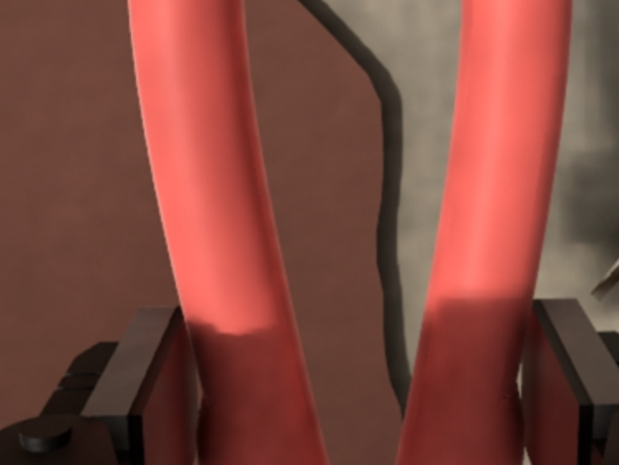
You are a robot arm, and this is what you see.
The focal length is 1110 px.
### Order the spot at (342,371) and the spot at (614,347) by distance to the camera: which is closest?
the spot at (614,347)

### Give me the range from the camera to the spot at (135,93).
roughly 23.2 cm

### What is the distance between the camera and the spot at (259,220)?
roughly 14.3 cm

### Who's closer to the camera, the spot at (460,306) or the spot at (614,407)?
the spot at (614,407)

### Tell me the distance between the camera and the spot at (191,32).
roughly 13.4 cm

